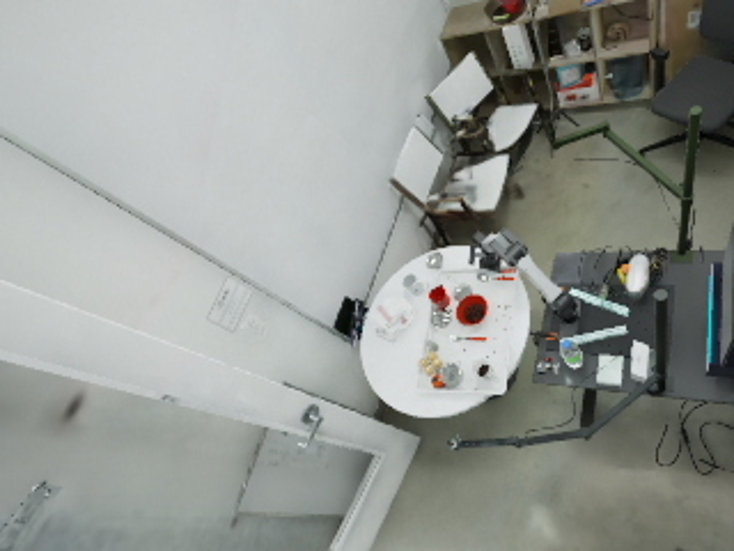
The distance between the lens and the point at [283, 366] is 7 feet.
The dark grey chair @ [732, 12] and the white tray @ [489, 324] are 7 feet apart.
The distance from the camera to the white tray @ [489, 324] comes out to 6 feet.
The estimated distance from the point at [370, 391] to the point at [40, 134] is 6 feet.
The distance from the camera to the dark grey chair @ [732, 12] is 7 feet.
The depth at the point at [375, 157] is 9 feet.
The distance from the camera to the point at [450, 207] is 10 feet.
Subtracting the depth of the point at [40, 134] from that of the point at [370, 391] gives 4 feet.
